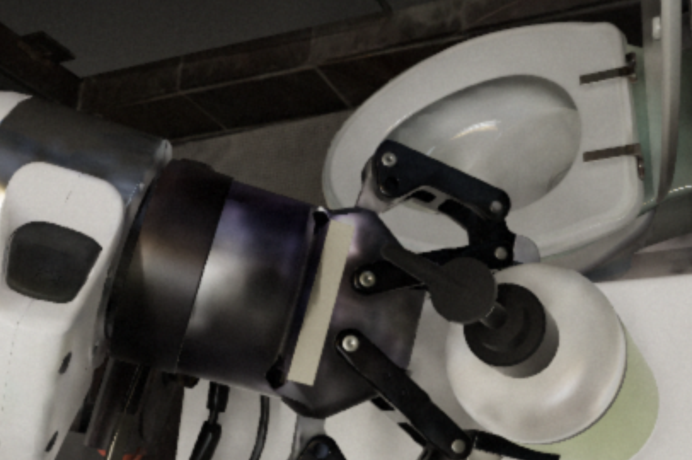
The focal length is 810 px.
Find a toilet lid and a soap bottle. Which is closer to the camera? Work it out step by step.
Toilet lid: pixel (662, 21), depth ~ 65.4 cm
Soap bottle: pixel (592, 380), depth ~ 27.7 cm
Compare the depths: 27.7 < 65.4
Closer to the camera: soap bottle
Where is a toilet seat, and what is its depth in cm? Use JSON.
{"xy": [619, 188], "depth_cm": 97.9}
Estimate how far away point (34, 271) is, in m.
0.222
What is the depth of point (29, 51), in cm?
161.3
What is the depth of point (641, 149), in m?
0.987
